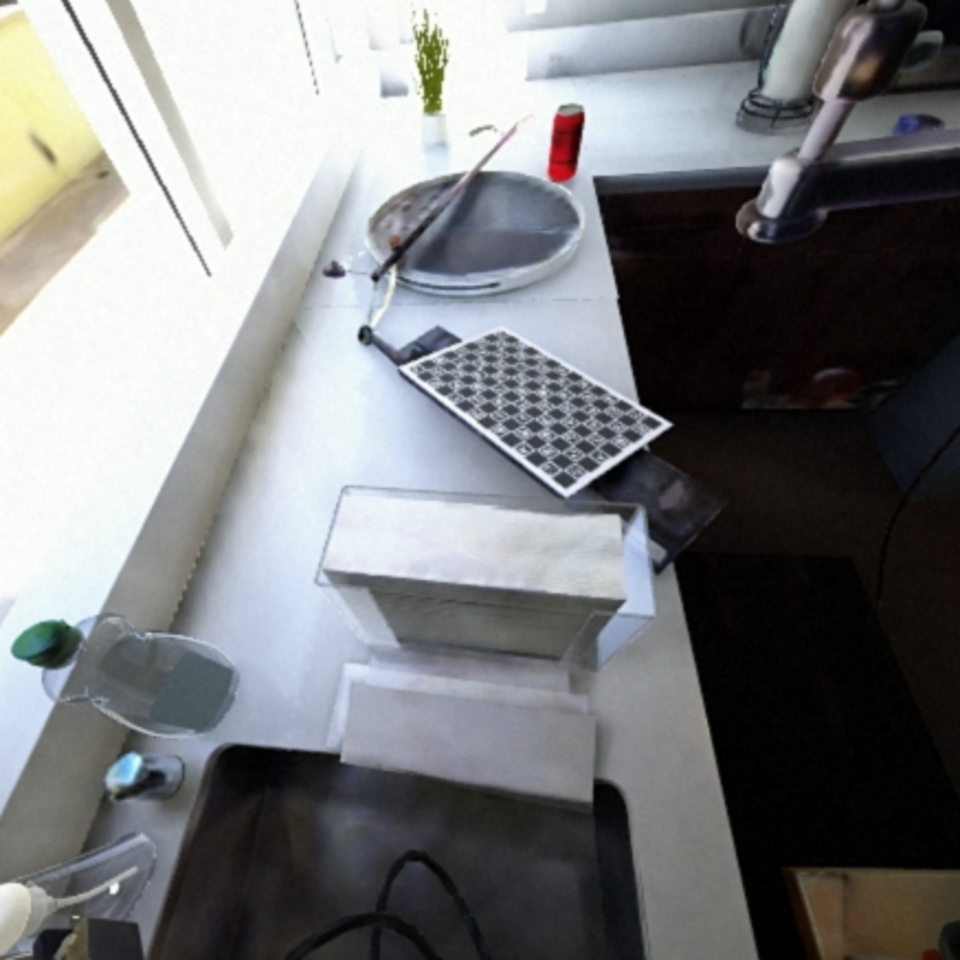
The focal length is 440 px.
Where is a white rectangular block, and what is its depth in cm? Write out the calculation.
Pixel: (477, 756)
Edge pixels: (334, 706), (595, 755)
Size in the image = √((595 - 334)² + (755 - 706)²) = 266 px
Actual size ≈ 26.0 cm
Distance from the camera = focal length × actual size / size in the image = 440 × 26.0 / 266 = 43.0 cm
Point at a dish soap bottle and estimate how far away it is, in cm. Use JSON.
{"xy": [124, 664], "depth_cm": 33.1}
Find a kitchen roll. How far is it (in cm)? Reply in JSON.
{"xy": [807, 45], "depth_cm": 93.5}
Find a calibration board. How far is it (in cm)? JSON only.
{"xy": [504, 403], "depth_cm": 55.2}
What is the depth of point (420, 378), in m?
0.581
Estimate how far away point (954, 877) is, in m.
0.401
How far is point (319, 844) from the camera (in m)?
0.542
